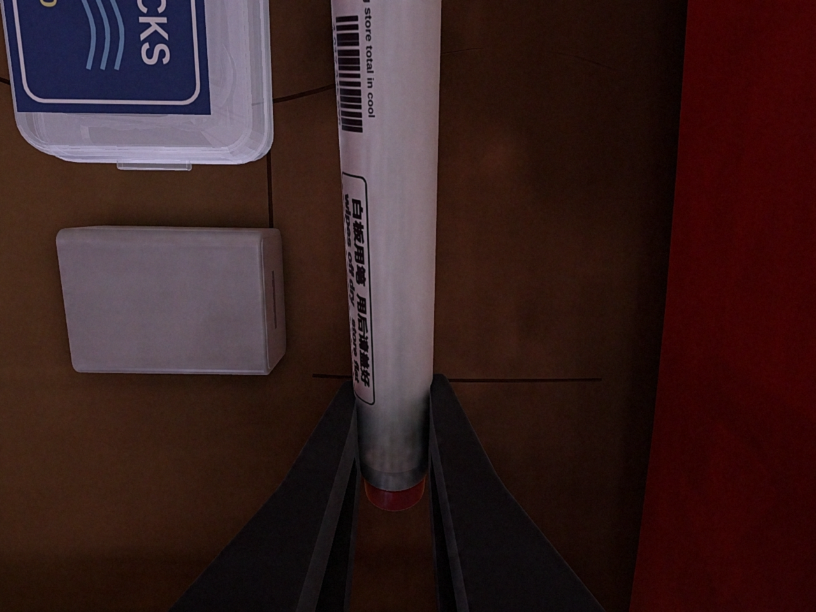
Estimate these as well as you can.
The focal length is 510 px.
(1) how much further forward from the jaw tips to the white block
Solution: 1.7 centimeters
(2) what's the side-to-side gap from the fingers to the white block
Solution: left by 5.7 centimeters
